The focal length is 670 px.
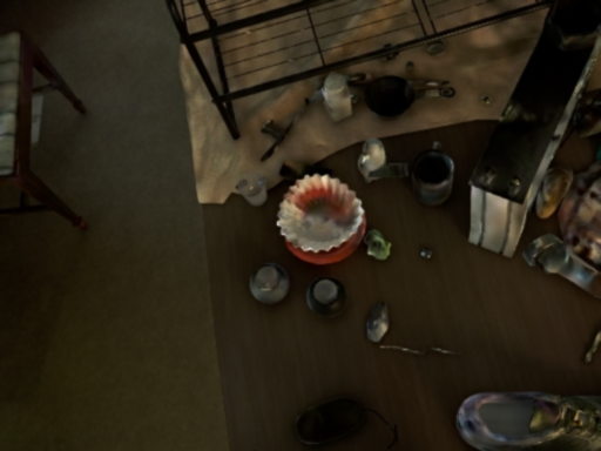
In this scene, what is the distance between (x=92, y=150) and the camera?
91.83 inches

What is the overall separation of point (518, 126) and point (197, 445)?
1.339 metres

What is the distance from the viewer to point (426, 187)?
1.157m

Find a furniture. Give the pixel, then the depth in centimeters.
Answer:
(18,150), 183.7 centimeters

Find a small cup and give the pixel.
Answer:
(248,183)

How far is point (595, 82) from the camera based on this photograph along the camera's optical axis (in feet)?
4.166

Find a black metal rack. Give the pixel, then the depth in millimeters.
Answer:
(206, 33), 1051 millimeters

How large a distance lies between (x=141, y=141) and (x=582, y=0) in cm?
162.4

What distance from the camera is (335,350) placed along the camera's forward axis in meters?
1.154

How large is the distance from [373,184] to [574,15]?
0.439 metres

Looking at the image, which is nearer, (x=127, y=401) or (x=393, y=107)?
(x=393, y=107)

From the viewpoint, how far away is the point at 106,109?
238.8 centimetres

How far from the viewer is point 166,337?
2.030m

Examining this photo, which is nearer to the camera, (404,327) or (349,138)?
(404,327)

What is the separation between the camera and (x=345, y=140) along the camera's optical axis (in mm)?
1303

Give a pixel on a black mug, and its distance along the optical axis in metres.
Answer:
(431,188), 1.156 metres

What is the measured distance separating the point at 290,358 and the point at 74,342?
3.766 feet

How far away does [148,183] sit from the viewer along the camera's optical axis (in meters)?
2.243

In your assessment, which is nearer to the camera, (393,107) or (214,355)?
(393,107)

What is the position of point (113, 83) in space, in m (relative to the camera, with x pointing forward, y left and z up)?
(2.426, 0.674, 0.509)

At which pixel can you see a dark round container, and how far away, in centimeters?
[335,305], 113.3 centimeters

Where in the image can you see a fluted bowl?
(306, 223)

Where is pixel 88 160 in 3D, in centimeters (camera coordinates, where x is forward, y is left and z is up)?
(232.0, 72.9, 22.4)
